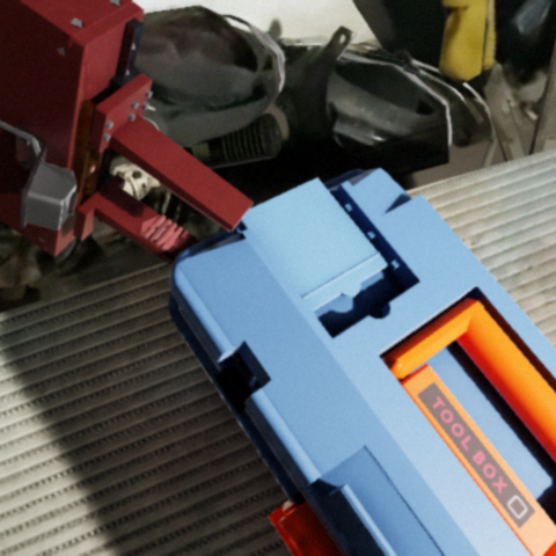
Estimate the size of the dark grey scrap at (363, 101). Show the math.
Actual size ≈ 23.1 cm
Opposite edges: (310, 58), (441, 164)
Size in pixels = √((441 - 310)² + (164 - 58)²) = 169 px
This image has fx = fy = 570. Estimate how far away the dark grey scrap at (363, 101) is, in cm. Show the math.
Distance from the camera = focal length × actual size / size in pixels = 570 × 23.1 / 169 = 77.9 cm
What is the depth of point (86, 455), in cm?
41.8
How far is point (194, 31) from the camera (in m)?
0.728
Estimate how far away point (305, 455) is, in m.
0.274
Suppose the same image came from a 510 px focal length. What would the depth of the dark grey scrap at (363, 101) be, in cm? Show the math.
Distance from the camera = focal length × actual size / size in pixels = 510 × 23.1 / 169 = 69.7 cm
